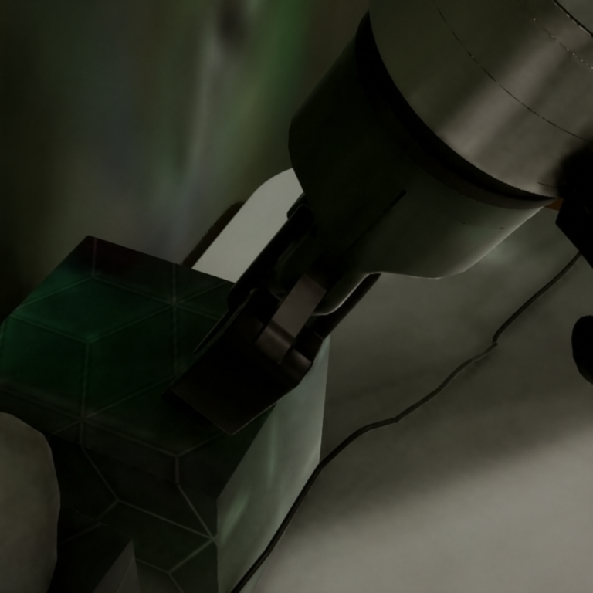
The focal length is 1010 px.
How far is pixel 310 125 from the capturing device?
29.4 centimetres

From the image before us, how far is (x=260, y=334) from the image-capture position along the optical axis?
292 millimetres

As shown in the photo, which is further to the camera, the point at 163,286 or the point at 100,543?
the point at 163,286

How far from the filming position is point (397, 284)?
637mm

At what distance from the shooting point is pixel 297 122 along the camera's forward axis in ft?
0.994

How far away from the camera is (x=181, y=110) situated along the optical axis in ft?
2.001

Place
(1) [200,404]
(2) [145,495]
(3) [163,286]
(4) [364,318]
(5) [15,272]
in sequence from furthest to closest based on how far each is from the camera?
(4) [364,318] > (5) [15,272] > (3) [163,286] > (2) [145,495] > (1) [200,404]

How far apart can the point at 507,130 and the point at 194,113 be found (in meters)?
0.410

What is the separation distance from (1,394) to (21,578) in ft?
0.413

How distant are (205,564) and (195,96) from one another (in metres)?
0.319

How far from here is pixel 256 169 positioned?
0.760 m

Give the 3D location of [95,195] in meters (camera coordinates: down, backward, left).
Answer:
(-0.054, -0.544, 0.108)

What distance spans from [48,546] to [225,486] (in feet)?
0.299

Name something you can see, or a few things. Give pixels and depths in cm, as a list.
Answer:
- keyboard cable (316, 472): 46.2 cm

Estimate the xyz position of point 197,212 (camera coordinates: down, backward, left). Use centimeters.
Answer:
(-5.6, -67.9, 6.7)

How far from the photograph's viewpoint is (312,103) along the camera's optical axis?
0.296 meters

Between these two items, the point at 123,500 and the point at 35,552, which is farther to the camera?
the point at 123,500

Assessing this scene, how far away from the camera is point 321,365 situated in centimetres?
46.2
